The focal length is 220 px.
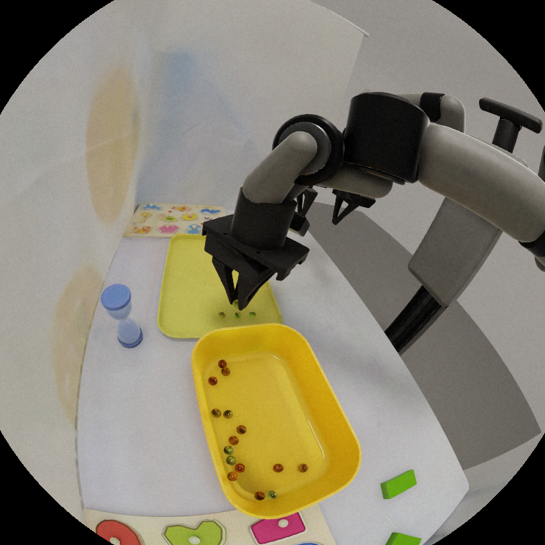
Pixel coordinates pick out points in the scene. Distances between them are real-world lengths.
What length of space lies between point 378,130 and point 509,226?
0.124 meters

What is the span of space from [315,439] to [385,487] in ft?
0.442

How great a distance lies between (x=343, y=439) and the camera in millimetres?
196

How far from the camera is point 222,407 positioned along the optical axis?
9.33 inches

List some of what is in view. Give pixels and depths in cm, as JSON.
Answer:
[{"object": "blue sand timer", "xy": [116, 296], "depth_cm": 21.7}, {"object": "wooden animal puzzle board", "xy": [177, 214], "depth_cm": 58.3}, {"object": "green block", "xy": [394, 486], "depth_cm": 15.8}, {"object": "wooden shape puzzle board", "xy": [312, 513], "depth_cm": 13.7}]

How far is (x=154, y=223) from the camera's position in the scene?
20.41 inches

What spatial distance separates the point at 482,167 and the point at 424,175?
1.80 inches

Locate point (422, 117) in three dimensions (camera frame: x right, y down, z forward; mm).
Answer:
(100, -103, 94)

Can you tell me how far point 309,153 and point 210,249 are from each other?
13.7cm

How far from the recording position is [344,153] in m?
0.135

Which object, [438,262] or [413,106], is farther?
[438,262]

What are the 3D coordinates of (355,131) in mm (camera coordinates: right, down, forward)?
(57, -96, 120)

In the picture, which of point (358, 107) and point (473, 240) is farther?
point (473, 240)

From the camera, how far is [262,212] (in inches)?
7.08

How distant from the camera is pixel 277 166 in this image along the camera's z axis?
0.472 feet

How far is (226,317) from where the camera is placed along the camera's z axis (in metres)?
0.356

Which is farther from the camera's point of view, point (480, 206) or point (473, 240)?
point (473, 240)

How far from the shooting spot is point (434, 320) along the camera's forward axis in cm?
58.9
